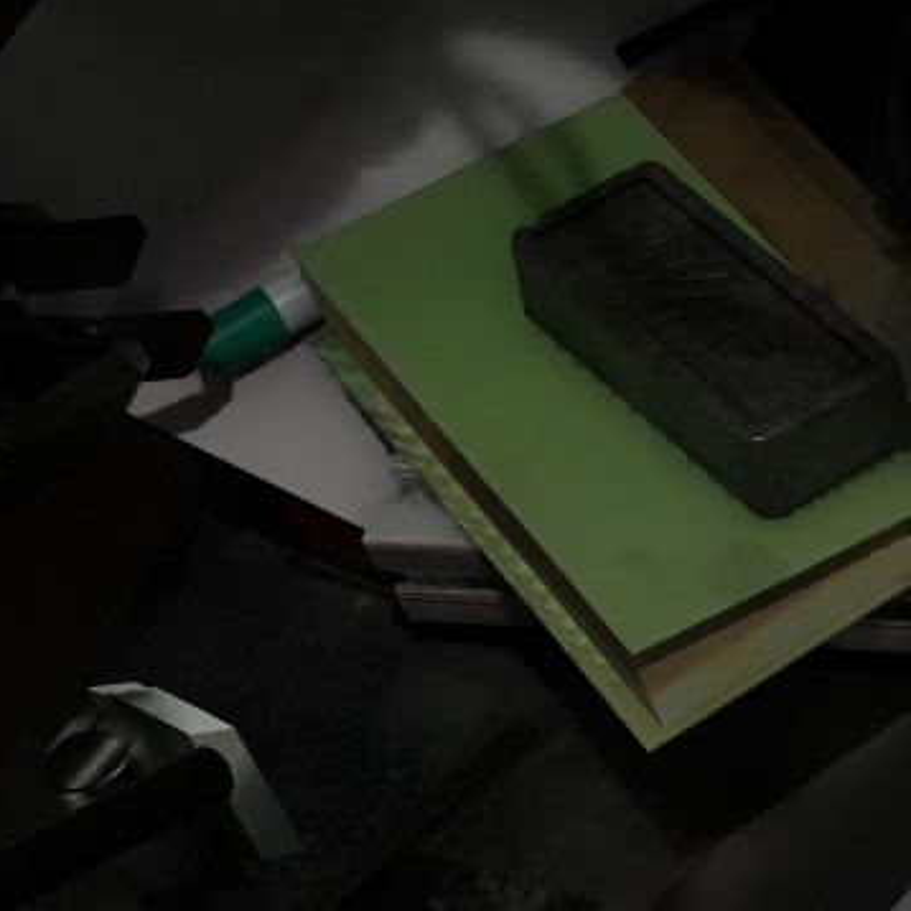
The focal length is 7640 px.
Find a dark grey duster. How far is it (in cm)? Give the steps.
Position in the image: (599, 268)
Edges: (642, 416), (778, 259)
Apparent size = √((778 - 642)² + (416 - 259)²) = 208 px
Actual size ≈ 5.6 cm
Depth = focal length × actual size / apparent size = 7640 × 5.6 / 208 = 205.7 cm
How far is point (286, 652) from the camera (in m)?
2.177
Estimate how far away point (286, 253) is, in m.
2.203
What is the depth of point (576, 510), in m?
2.044
